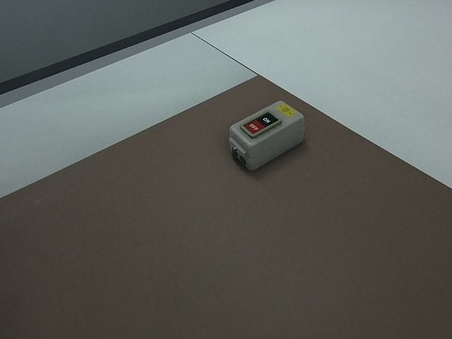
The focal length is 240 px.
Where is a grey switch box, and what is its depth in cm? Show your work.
Pixel: (259, 144)
Endpoints: (233, 153), (300, 113)
Size in pixels = √((300 − 233)² + (153 − 113)²) = 78 px
Actual size ≈ 11.3 cm
Depth = focal length × actual size ÷ size in pixels = 240 × 11.3 ÷ 78 = 34.8 cm
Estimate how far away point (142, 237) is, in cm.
30.9
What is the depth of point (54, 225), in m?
0.336
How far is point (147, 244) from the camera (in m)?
0.301
